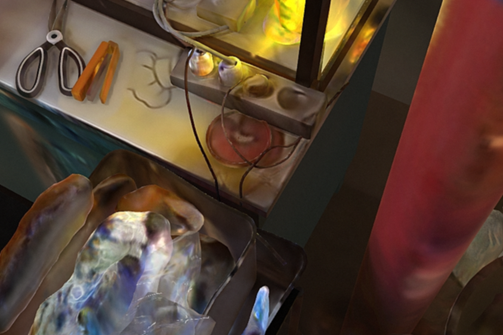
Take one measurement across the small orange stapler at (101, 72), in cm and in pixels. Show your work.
Actual span ≈ 4.0 cm
Endpoints: (85, 67), (113, 76)
Apparent span = √((113 − 85)² + (76 − 67)²) = 29 px
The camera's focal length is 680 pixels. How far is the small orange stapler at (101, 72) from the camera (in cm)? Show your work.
Depth = focal length × actual span / apparent span = 680 × 4.0 / 29 = 93.8 cm
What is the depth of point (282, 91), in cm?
88.7
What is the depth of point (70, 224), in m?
0.736
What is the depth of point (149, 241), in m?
0.716
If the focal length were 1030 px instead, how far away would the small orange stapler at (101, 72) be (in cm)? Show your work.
Depth = focal length × actual span / apparent span = 1030 × 4.0 / 29 = 142.1 cm
